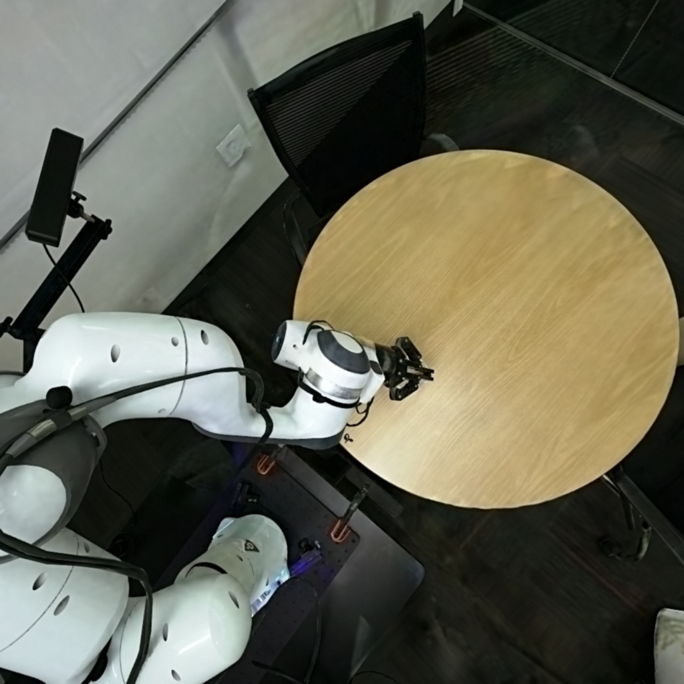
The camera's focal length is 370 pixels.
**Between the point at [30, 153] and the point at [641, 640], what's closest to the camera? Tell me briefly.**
The point at [30, 153], I think.

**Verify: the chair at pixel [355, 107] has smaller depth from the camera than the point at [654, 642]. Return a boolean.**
true

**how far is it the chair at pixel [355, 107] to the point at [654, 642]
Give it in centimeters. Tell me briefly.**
Somewhere around 204.1cm.

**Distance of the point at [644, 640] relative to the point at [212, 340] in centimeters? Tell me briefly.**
About 188.0cm, straight-line.

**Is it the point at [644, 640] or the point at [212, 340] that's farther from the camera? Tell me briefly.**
I think the point at [644, 640].

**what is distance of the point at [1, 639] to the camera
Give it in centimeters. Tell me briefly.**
Its depth is about 31.4cm.

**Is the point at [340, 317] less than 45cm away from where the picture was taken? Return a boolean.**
false

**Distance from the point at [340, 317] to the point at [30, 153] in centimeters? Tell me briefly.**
About 91.2cm apart.

